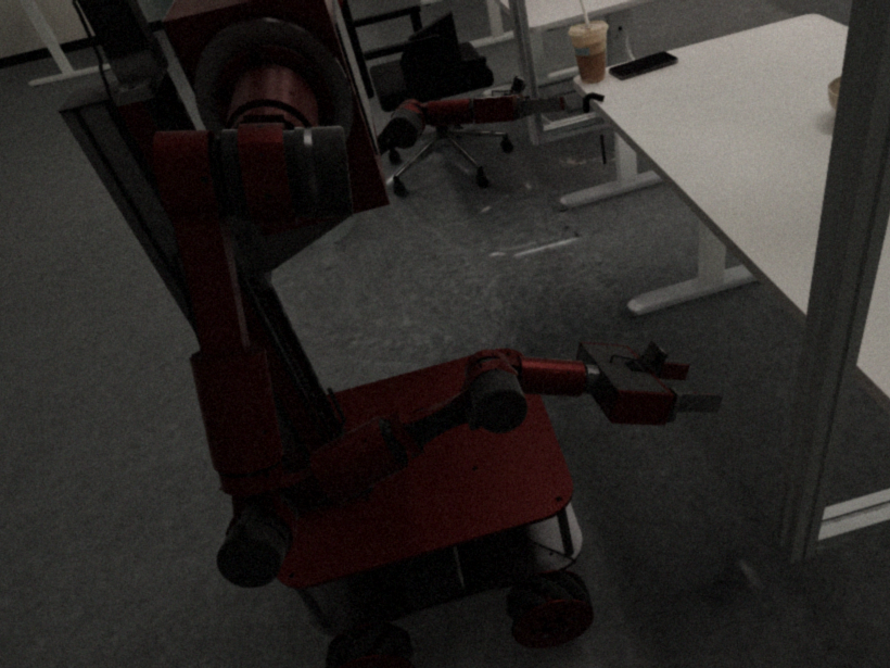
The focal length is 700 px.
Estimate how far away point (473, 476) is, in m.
1.428
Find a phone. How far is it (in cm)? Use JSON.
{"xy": [662, 62], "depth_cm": 181.9}
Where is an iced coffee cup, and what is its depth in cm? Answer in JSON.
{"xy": [589, 73], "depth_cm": 179.7}
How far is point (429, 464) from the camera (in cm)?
147.2
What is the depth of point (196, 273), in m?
0.675
